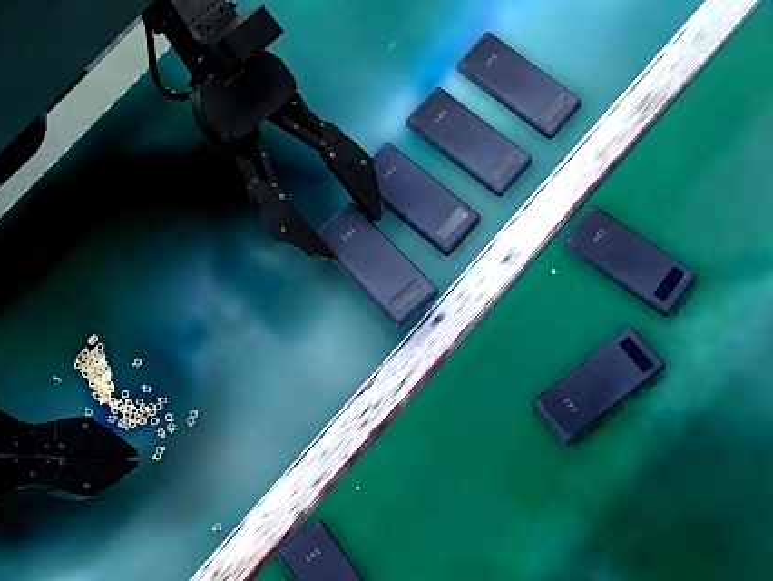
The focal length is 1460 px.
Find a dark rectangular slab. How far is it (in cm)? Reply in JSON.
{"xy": [396, 275], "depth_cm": 124.9}
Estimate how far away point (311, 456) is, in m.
1.25
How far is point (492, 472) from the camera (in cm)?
125.0
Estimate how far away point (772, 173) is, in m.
1.33
